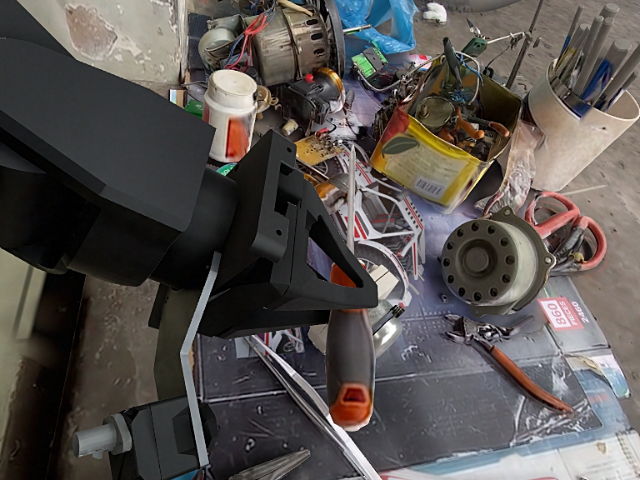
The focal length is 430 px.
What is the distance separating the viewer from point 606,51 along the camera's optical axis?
1.431 ft

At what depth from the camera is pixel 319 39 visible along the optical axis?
0.490 m

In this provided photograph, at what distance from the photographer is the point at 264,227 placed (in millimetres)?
157

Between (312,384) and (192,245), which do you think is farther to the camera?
(312,384)

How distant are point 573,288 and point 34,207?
503 mm

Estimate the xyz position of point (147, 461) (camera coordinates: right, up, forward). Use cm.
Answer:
(-5.4, -6.9, 13.4)

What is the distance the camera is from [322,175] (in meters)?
0.452

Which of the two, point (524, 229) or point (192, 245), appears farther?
point (524, 229)

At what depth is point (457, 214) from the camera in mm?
496

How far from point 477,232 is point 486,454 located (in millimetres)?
182

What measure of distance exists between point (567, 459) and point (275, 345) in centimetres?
26.0

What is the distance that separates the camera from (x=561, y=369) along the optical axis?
405 millimetres

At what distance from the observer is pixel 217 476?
0.927 ft

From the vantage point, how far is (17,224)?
6.24 inches

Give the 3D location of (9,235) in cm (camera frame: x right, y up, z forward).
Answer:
(-11.9, 0.2, 16.4)

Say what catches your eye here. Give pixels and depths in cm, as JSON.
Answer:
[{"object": "long narrow strip", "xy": [342, 439], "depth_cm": 30.6}, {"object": "grey round motor", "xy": [507, 273], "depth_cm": 35.5}]

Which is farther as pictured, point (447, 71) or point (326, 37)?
point (447, 71)

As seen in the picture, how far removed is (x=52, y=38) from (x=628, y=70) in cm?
47.6
